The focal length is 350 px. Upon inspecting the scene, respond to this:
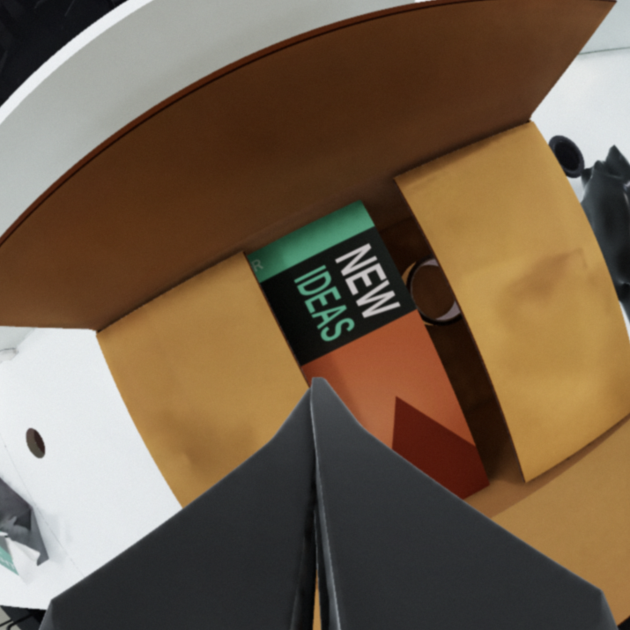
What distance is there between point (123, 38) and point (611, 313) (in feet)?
1.371

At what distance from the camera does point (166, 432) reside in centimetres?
23.5

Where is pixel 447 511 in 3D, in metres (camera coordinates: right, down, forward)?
(0.012, 0.018, 0.027)

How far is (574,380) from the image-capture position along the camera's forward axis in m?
0.217

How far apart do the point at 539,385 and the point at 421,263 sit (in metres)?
0.203

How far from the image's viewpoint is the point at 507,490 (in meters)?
0.234

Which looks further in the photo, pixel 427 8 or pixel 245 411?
pixel 245 411

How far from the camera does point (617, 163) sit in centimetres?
30.9

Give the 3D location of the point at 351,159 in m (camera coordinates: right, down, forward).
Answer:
(0.021, -0.090, 0.184)

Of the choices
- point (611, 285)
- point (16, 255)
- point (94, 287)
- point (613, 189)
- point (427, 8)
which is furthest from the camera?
point (613, 189)

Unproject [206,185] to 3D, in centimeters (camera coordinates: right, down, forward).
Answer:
(-5.0, -5.9, 14.6)

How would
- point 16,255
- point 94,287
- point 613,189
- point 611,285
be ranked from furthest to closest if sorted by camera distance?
point 613,189 → point 611,285 → point 94,287 → point 16,255

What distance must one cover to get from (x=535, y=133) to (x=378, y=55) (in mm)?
194

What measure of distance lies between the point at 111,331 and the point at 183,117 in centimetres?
19.6

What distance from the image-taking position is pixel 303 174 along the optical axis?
7.06 inches

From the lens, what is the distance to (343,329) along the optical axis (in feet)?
0.863

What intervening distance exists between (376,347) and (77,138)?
0.993 feet

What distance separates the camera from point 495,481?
0.256m

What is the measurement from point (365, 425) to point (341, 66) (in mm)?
240

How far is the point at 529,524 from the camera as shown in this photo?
7.64 inches

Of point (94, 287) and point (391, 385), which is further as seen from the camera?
point (391, 385)

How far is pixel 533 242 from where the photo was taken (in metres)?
0.219

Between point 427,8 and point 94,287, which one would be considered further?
point 94,287
